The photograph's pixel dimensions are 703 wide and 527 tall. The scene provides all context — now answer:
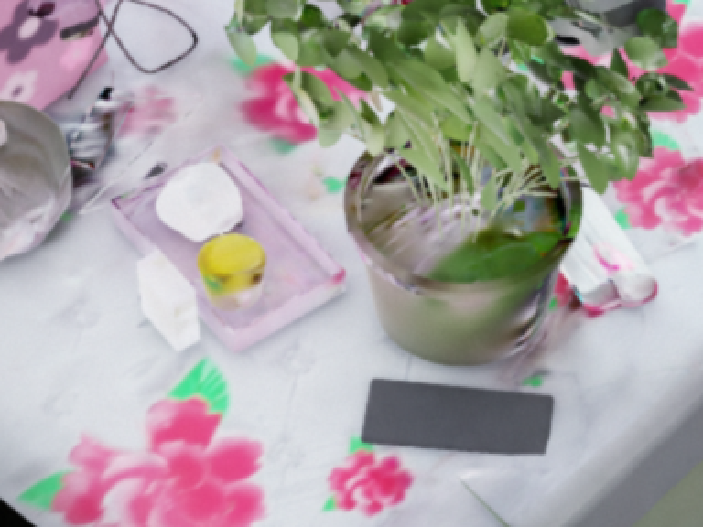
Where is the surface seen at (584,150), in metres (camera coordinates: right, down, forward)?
(0.198, -0.095, 2.279)

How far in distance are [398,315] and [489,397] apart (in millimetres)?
111

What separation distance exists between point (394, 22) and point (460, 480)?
414mm

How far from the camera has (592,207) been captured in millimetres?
2530

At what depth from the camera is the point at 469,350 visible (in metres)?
2.418

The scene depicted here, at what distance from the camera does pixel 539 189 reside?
2.426 meters

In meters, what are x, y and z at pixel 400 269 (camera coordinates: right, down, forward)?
(0.042, 0.006, 2.339)

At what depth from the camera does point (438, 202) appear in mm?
2415

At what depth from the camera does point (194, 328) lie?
2.461 meters

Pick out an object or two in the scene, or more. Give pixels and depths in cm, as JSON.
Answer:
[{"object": "dark grey slab", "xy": [522, 434], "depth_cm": 238.6}, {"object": "leafy plant", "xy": [445, 204], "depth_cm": 241.3}, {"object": "small white carton", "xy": [169, 310], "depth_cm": 243.2}]

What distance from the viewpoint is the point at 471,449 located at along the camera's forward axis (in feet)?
7.803

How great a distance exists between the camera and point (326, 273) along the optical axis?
2518 mm

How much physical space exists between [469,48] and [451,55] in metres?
0.039

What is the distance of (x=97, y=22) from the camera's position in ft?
8.796
